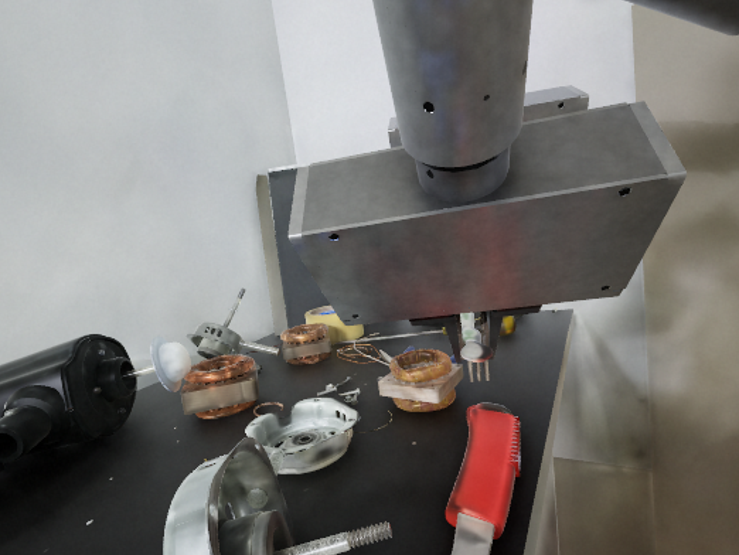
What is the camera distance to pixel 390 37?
115 millimetres

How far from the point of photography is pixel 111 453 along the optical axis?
0.388m

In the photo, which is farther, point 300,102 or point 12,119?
point 300,102

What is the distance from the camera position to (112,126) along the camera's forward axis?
601 millimetres

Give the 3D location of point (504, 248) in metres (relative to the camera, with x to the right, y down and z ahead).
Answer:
(0.058, -0.012, 0.176)

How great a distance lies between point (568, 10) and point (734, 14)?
451mm

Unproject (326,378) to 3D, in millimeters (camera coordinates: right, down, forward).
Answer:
(-56, 131, 516)

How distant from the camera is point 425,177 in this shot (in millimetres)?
158

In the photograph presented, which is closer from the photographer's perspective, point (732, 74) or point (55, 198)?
point (55, 198)

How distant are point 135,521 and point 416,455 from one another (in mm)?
208

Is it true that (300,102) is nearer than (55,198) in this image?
No

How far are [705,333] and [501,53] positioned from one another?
76.3cm

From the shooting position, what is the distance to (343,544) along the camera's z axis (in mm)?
191

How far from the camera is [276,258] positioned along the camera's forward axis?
2.666 feet

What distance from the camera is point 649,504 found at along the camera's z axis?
0.735 m

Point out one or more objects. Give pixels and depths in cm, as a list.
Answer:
- red box cutter knife (489,462): 27.0 cm
- white green toothbrush (469,351): 26.3 cm
- small silver motor (227,339): 62.0 cm
- copper wound motor stator (404,381): 39.0 cm
- grey motor end housing (309,449): 30.0 cm

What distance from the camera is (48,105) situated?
0.533m

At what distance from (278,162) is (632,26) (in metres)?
0.677
